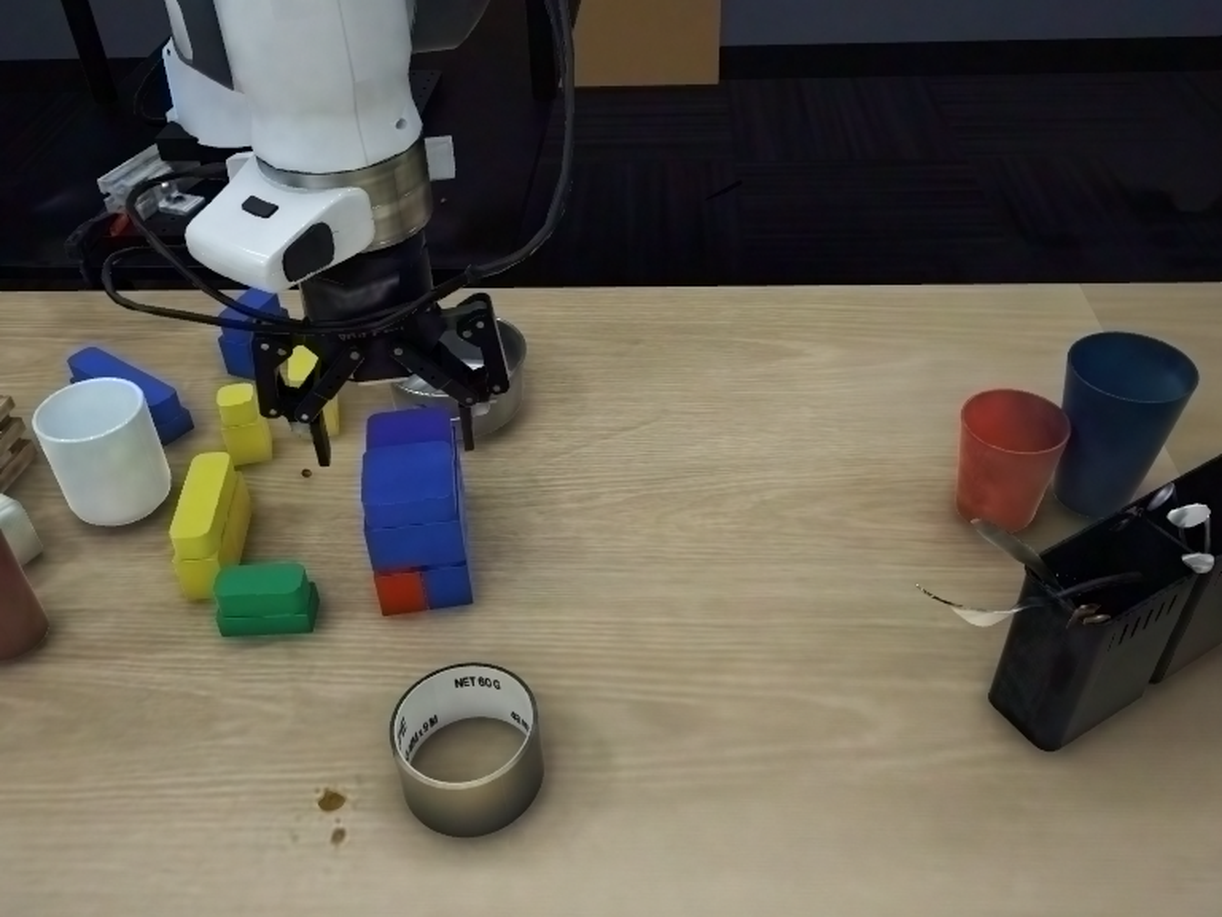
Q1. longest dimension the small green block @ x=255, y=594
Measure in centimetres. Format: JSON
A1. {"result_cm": 6.8}

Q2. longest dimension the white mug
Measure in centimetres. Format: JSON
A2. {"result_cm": 11.3}

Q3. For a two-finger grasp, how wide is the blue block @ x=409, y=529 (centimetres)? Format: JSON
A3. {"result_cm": 6.8}

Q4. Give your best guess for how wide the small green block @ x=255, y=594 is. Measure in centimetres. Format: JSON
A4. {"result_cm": 4.8}

